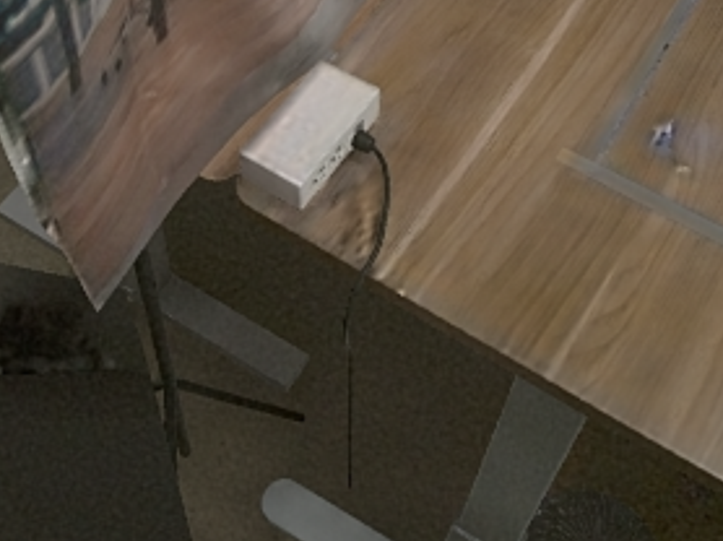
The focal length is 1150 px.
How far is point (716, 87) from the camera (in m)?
1.17
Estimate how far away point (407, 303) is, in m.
1.04
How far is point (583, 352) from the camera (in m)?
1.00
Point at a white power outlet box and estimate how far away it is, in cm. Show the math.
Location: (336, 113)
Edge pixels: (262, 189), (356, 77)
Size in the image = √((356 - 262)² + (189 - 77)²) = 146 px
Physical size ≈ 14.5 cm
Distance = focal length × physical size / size in the image = 1150 × 14.5 / 146 = 114.2 cm
